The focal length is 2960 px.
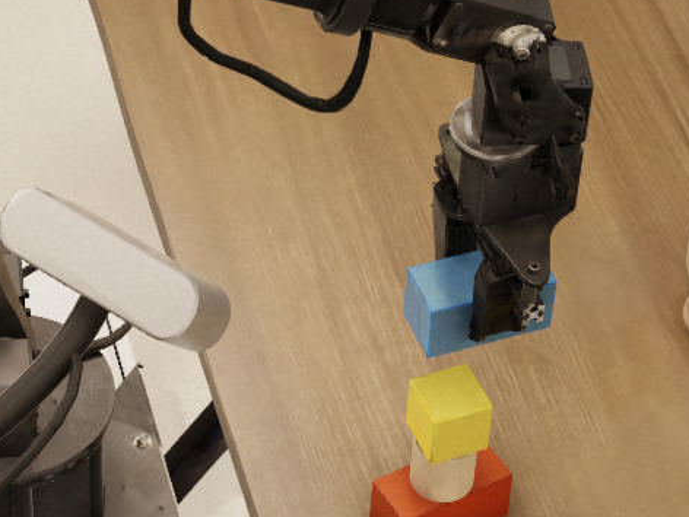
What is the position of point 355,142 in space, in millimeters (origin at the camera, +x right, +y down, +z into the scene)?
(6, -62, 1586)

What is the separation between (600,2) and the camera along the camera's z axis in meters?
1.676

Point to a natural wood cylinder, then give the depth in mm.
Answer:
(425,475), 1363 mm

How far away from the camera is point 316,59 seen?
163.2 centimetres

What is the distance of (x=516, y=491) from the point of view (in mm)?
1418

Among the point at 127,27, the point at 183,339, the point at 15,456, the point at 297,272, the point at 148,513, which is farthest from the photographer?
the point at 127,27

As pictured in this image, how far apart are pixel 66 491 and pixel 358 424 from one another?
17.1 centimetres

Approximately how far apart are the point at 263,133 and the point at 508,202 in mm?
335

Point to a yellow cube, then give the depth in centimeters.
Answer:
[451, 406], 133.5 centimeters

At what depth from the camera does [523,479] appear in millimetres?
1423

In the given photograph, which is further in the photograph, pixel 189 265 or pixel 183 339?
pixel 189 265

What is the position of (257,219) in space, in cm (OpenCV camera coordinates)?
(-4.5, -2.0, 154.1)

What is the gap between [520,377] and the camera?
1.470 m

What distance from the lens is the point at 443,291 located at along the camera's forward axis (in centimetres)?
131.7

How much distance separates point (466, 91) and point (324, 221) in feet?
0.426

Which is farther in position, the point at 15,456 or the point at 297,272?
the point at 297,272

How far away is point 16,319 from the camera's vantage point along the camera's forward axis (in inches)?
50.90

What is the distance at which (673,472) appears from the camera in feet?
4.693

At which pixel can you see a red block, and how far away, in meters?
(390, 513), 1.373 meters

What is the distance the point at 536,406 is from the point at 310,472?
4.74 inches
